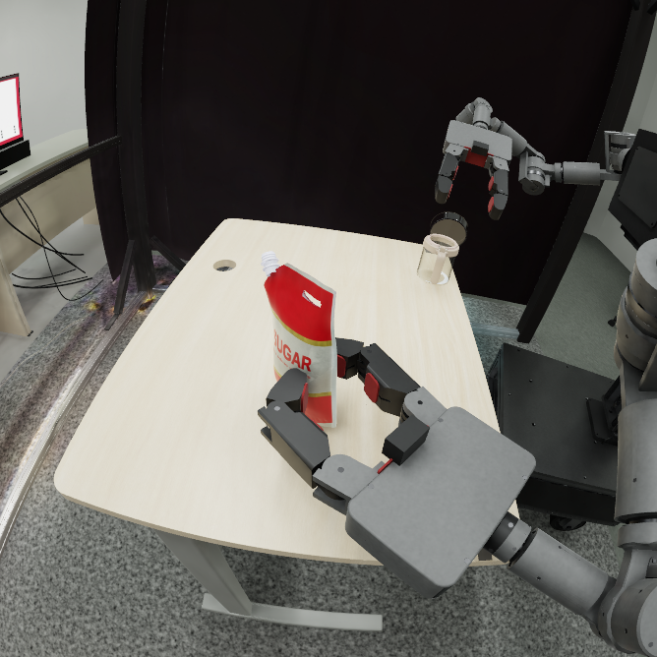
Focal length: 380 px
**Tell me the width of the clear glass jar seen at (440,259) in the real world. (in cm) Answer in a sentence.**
Measured across, the clear glass jar seen at (440,259) comes to 7.7 centimeters.

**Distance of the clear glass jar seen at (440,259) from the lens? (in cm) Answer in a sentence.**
Seen from the camera, the clear glass jar seen at (440,259) lies at a depth of 74.9 centimeters.

